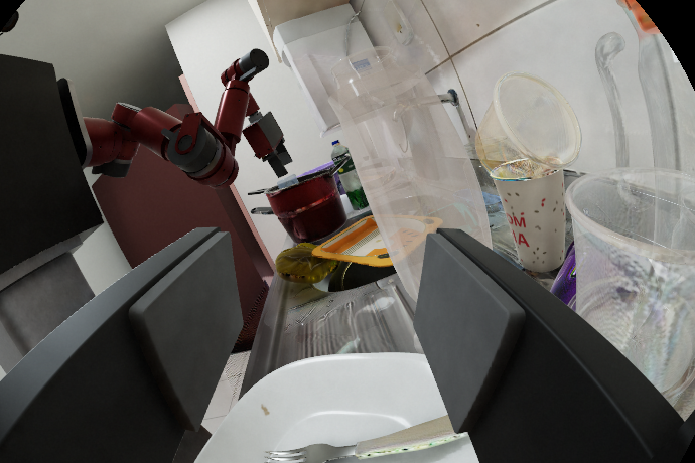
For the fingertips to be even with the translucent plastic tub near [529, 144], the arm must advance 22.1 centimeters.
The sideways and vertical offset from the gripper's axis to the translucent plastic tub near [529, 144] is 23.3 centimeters to the right and 6.4 centimeters up.
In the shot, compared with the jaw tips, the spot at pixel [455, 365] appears lower.
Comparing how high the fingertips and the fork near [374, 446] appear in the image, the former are higher.
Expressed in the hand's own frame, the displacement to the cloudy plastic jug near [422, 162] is 6.8 centimeters to the right, 2.6 centimeters up and 14.0 centimeters forward.
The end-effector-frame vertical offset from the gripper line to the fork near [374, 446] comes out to 13.9 centimeters down.
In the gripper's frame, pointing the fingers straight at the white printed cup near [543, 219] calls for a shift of 21.0 centimeters to the right and 1.4 centimeters down.
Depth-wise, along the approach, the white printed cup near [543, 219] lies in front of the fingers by 15.5 centimeters.
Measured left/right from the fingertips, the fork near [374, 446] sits 2.9 centimeters to the right.
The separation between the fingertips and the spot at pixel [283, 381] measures 21.4 centimeters.
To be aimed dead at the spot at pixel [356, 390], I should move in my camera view down.
